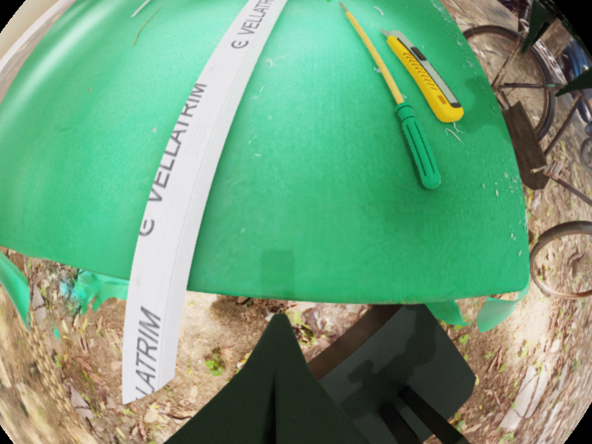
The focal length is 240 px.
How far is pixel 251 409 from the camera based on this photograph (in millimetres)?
33

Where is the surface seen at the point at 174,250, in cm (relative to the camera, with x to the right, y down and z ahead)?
(-8.4, 1.9, 15.0)

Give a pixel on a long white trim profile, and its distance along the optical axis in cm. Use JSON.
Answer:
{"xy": [157, 347], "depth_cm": 13.6}

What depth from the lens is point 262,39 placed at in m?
0.21

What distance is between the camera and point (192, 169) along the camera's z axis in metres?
0.16

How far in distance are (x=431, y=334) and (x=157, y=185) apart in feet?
2.94

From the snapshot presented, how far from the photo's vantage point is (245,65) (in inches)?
7.53

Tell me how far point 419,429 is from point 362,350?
0.49m

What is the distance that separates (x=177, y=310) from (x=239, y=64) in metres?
0.22

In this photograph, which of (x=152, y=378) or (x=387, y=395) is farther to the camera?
(x=387, y=395)

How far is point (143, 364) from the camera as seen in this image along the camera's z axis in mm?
132

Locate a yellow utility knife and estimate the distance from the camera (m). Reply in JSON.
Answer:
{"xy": [453, 110], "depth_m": 0.198}

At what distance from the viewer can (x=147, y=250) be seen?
0.491ft

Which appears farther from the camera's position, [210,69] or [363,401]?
[363,401]

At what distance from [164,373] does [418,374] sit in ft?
2.84

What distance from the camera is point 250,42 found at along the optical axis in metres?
0.19

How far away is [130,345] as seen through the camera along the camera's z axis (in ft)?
0.44

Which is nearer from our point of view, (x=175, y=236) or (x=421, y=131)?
(x=175, y=236)

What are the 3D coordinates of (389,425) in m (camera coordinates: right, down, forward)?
(0.304, 0.642, 0.528)
